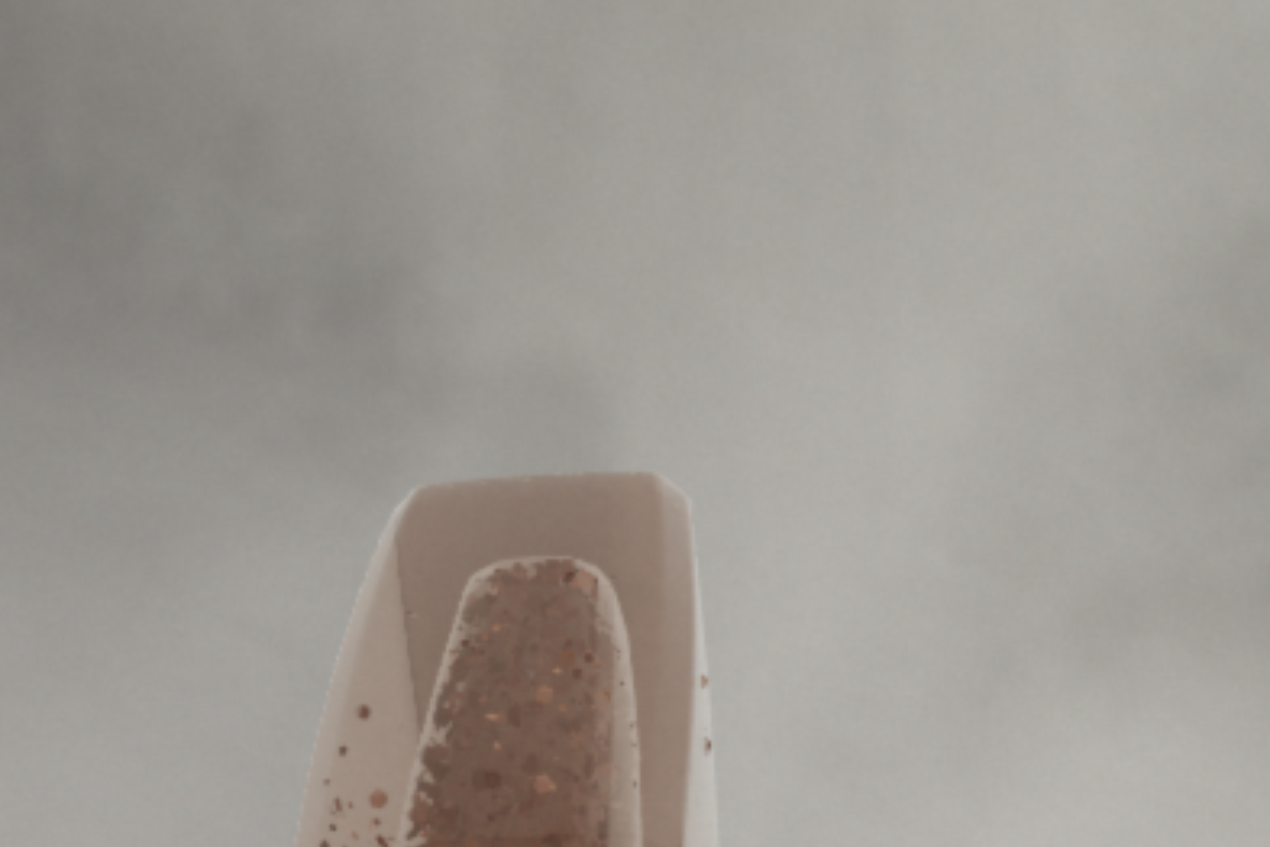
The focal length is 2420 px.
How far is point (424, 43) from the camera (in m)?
0.165
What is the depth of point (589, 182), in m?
0.169
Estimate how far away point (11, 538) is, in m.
0.183
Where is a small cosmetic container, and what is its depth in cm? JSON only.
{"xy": [554, 774], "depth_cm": 12.0}
